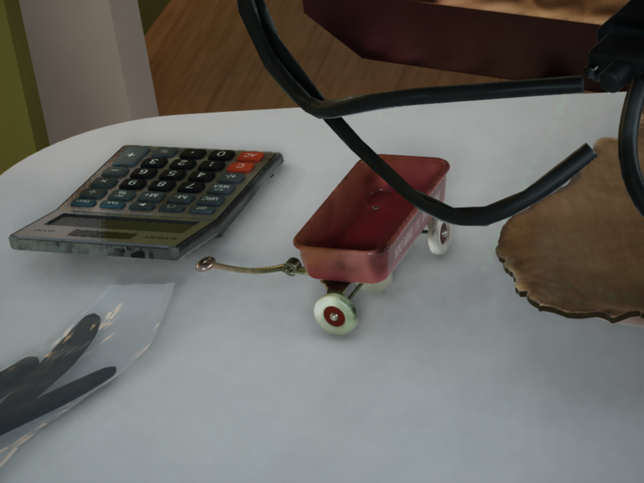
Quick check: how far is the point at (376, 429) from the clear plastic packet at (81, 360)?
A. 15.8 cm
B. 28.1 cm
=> A
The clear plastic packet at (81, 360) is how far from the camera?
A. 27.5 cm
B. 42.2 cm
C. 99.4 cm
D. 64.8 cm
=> C
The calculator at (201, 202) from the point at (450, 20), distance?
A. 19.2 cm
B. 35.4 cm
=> B
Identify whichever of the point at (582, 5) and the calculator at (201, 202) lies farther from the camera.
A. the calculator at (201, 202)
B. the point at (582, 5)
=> B
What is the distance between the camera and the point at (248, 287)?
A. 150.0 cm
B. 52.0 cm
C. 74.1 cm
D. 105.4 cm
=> D
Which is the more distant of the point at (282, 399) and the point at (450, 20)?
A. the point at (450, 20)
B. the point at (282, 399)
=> A
